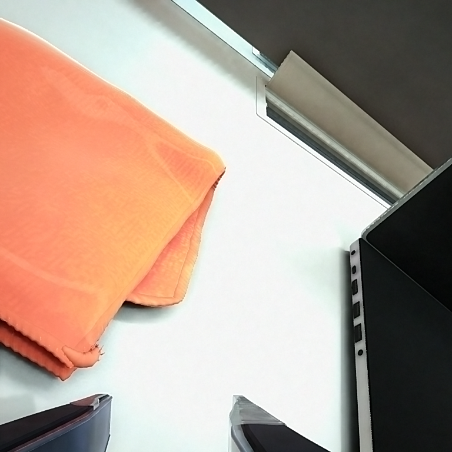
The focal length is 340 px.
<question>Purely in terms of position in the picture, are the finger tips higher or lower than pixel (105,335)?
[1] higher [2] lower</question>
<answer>[2]</answer>
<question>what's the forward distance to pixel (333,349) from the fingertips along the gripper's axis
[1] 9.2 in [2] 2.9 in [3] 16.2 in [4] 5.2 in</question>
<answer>[4]</answer>
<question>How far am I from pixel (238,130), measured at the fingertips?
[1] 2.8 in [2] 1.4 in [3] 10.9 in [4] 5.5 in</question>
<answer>[3]</answer>
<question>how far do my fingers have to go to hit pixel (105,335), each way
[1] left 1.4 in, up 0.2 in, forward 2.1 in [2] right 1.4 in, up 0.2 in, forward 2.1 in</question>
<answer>[1]</answer>
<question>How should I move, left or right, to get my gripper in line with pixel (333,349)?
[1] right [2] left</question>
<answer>[1]</answer>
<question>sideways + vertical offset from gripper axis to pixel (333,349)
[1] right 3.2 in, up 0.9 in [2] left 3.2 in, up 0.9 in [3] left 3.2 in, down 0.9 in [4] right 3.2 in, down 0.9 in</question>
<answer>[4]</answer>
